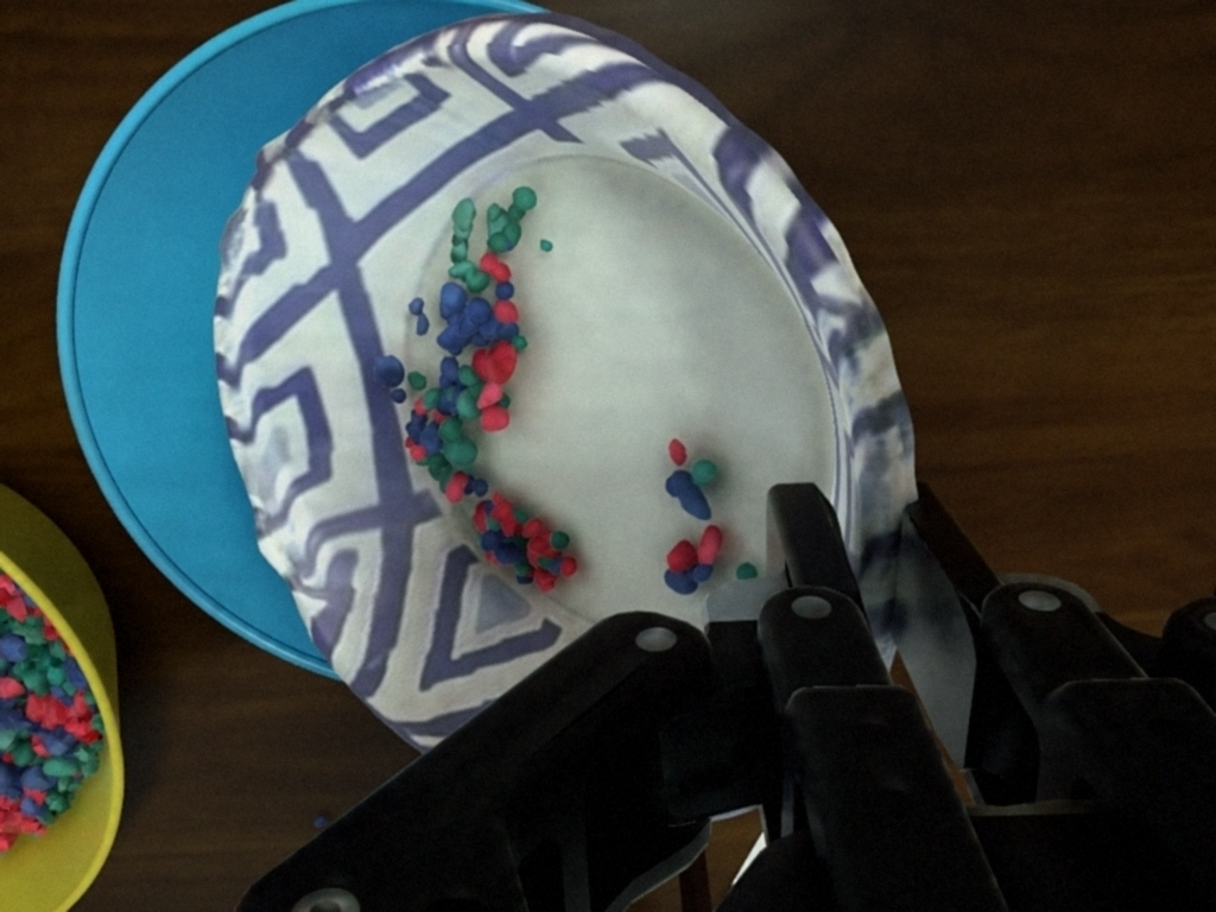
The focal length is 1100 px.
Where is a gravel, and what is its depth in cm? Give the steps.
Pixel: (505, 330)
Edge pixels: (484, 373), (516, 309)
Apparent size = √((516 - 484)² + (373 - 309)²) = 72 px
Physical size ≈ 1.6 cm
Distance = focal length × physical size / apparent size = 1100 × 1.6 / 72 = 24.4 cm
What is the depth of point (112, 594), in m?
0.36
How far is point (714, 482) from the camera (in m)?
0.22
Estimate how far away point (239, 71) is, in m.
0.24
